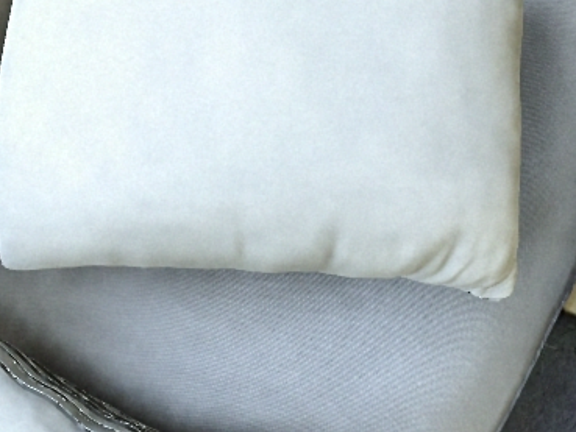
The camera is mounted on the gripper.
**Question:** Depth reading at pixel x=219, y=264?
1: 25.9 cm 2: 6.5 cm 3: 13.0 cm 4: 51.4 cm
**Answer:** 1

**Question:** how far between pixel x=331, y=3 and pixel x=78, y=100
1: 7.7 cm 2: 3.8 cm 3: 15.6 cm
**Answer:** 3

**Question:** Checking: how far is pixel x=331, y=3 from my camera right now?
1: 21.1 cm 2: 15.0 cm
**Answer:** 1

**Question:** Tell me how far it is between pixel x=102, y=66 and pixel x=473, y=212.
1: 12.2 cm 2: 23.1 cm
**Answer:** 2

